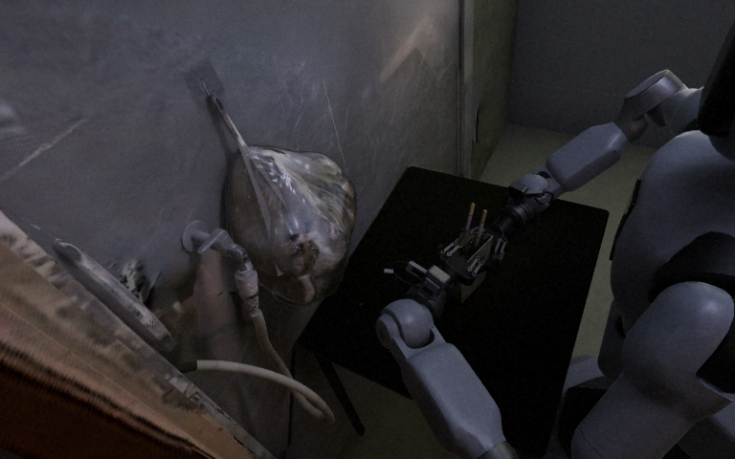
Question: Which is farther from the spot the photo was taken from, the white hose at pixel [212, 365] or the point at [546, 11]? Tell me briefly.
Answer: The farther one is the point at [546, 11].

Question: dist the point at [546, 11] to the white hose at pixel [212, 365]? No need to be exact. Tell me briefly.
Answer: Estimated: 215 cm.

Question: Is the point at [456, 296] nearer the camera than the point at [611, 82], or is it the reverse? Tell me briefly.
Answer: The point at [456, 296] is the nearer one.

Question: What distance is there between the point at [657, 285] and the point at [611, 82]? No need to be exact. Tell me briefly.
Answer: 201 cm or so.

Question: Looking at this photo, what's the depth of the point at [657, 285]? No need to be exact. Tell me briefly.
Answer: It's roughly 58 cm from the lens.

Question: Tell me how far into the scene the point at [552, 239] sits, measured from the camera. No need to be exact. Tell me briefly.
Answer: Approximately 122 cm.

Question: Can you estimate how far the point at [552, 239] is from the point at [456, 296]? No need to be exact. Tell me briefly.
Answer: 32 cm

